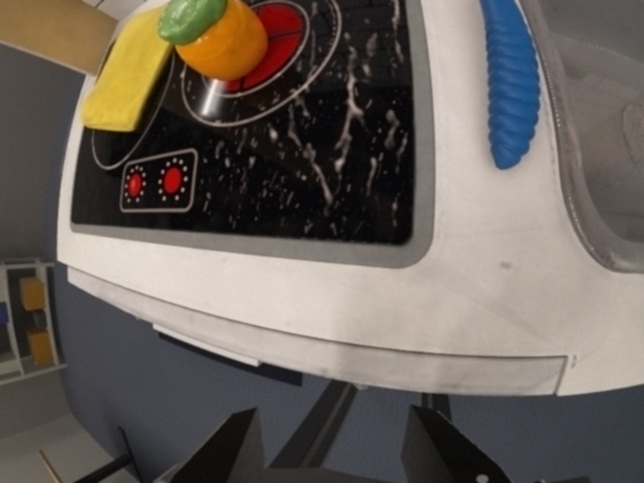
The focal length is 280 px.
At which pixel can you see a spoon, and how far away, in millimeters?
(505,49), 66 millimeters

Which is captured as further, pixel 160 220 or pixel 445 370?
pixel 160 220

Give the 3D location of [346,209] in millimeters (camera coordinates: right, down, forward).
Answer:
(9, -12, 100)

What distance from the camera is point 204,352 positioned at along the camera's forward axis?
3.666ft

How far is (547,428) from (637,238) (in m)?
1.179

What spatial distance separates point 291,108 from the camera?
4.22 inches

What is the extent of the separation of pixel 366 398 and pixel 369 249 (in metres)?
0.979

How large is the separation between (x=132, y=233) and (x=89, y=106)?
144mm

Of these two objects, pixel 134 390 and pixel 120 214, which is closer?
pixel 120 214

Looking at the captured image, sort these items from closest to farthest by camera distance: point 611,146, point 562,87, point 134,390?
1. point 562,87
2. point 611,146
3. point 134,390

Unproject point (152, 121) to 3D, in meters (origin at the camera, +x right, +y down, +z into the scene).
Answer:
(-0.104, -0.073, 0.138)

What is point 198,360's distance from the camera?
1.138 m

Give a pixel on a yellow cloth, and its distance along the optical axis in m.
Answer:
(132, 60), 0.144 m

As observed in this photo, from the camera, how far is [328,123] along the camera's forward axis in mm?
102

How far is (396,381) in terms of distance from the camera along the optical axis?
98 mm

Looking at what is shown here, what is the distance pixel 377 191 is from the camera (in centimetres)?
9.6

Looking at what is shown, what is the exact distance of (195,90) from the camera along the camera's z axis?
12.6 centimetres

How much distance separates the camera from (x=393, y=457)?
847mm

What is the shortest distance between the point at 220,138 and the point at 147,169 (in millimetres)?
58
